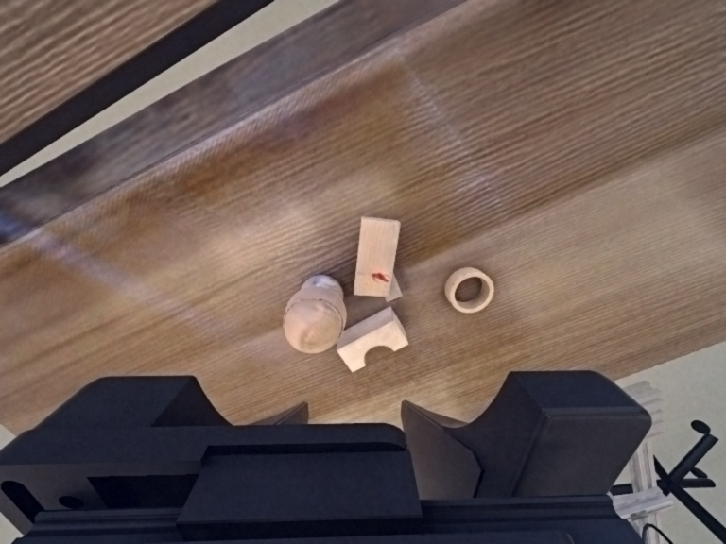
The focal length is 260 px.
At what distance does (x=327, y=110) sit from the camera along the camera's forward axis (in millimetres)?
206

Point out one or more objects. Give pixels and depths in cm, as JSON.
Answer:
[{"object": "wooden egg cup", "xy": [318, 283], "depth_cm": 24.0}, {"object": "wooden rectangular block", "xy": [368, 270], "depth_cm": 20.2}, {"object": "light wooden arch block", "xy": [354, 348], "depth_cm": 24.1}]

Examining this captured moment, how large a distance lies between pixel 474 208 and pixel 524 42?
0.124 metres

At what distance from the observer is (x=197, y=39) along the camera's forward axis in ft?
0.287

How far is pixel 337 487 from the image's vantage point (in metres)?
0.034

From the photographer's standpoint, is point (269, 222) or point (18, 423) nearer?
point (269, 222)

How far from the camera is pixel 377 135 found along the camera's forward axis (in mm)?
213

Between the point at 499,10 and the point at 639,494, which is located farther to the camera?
the point at 639,494

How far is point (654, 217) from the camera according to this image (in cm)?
24.3

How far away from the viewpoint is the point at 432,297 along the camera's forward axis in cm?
26.1

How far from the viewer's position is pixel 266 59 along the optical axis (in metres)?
0.187

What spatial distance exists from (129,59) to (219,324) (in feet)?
0.746

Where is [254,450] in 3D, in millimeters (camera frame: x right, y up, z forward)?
(-16, -26, 38)

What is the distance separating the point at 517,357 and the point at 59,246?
46.2 cm

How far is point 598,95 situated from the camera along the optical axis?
8.23 inches

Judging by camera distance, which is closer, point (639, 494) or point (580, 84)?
point (580, 84)

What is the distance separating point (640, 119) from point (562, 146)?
64 mm

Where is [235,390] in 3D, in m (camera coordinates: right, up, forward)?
(-0.141, -0.132, 0.289)
